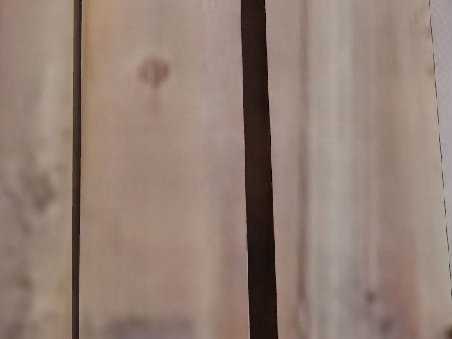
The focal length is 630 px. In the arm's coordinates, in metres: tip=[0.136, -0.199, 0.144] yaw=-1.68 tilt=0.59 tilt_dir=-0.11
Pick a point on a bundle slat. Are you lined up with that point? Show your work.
Bundle slat: at (377, 56)
Where the gripper would land: (260, 233)
Gap right in the image ~ 0.041 m
Gap up in the image ~ 0.062 m
Image right, in the arm's axes = (cos(yaw), sin(yaw)) = (cos(-1.68), sin(-1.68)) = (-0.109, -0.994)
Image up, in the arm's axes = (-sin(yaw), cos(yaw)) = (0.994, -0.109)
Move = gap right * image right + gap up * image up = 0.041 * (-0.109, -0.994) + 0.062 * (0.994, -0.109) = (0.057, -0.048) m
New position = tip + move = (0.136, -0.199) + (0.057, -0.048) = (0.193, -0.247) m
Length of the move = sqrt(0.057**2 + (-0.048)**2) = 0.075 m
Lined up (within 0.02 m)? 0.075 >= 0.02, so no
